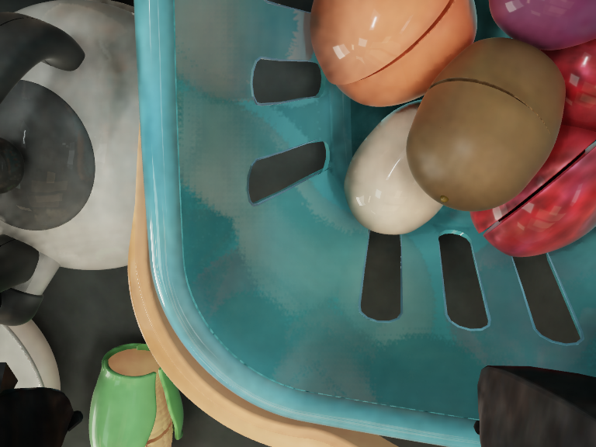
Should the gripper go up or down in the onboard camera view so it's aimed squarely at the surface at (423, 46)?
up
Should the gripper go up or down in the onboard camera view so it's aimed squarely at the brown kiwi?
up
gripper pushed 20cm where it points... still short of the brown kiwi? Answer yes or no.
no
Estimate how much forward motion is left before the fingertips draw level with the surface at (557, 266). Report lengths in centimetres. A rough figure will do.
13cm
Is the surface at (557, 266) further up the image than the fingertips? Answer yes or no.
yes
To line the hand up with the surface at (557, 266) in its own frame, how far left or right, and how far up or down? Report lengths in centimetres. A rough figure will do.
10cm to the right; 2cm down
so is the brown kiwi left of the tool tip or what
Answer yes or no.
no
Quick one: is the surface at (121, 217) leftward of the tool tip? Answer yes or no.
yes
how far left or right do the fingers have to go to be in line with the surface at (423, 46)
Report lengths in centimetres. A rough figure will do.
4cm to the right
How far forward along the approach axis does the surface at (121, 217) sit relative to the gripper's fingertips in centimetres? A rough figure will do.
14cm
